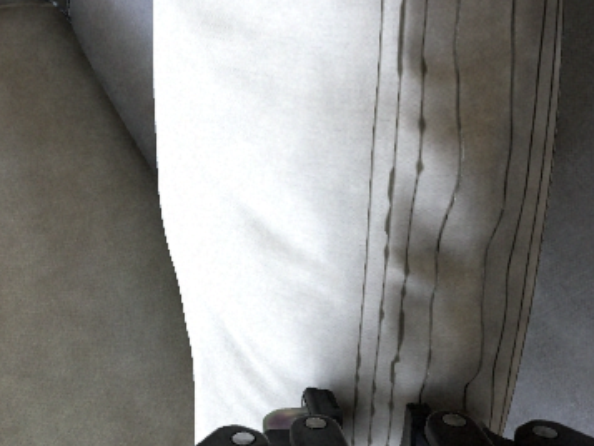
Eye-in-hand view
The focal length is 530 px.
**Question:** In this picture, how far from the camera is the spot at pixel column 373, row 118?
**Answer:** 108 mm.

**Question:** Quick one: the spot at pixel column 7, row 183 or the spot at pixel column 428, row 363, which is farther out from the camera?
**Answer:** The spot at pixel column 7, row 183.

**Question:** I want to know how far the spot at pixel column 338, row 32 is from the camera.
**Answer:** 103 mm.

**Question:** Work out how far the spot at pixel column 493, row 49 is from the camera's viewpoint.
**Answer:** 105 mm.

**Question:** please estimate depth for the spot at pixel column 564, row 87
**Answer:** 283 mm.

